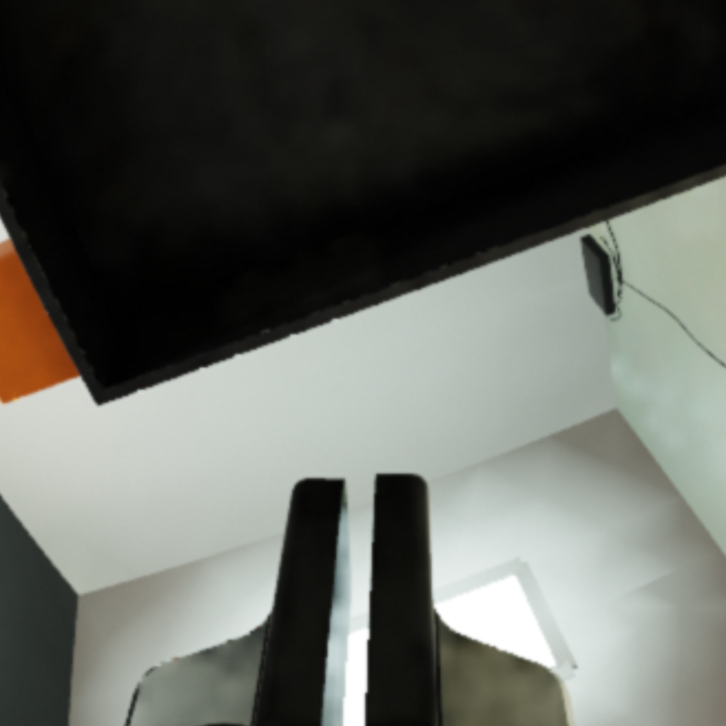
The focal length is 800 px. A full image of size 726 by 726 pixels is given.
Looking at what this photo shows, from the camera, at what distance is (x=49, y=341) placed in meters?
0.144

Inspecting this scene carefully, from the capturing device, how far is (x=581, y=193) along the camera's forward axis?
0.505 feet

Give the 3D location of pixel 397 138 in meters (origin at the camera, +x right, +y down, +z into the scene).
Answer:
(0.007, -0.047, 0.163)

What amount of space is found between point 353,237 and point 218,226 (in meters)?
0.029

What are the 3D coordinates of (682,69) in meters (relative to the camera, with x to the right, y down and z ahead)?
(0.073, -0.066, 0.165)

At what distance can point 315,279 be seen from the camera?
158mm

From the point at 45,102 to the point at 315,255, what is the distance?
0.212 ft

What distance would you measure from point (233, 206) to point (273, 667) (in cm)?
11.2

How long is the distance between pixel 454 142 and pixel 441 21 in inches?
1.04

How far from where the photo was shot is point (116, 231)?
6.37 inches

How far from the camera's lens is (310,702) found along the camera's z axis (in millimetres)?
69

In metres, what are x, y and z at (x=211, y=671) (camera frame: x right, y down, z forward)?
(-0.015, 0.031, 0.075)

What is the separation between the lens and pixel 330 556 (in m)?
0.085

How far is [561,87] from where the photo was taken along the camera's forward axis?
163 millimetres

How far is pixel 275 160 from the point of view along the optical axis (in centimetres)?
16.1

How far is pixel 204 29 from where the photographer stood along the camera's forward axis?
0.145 meters
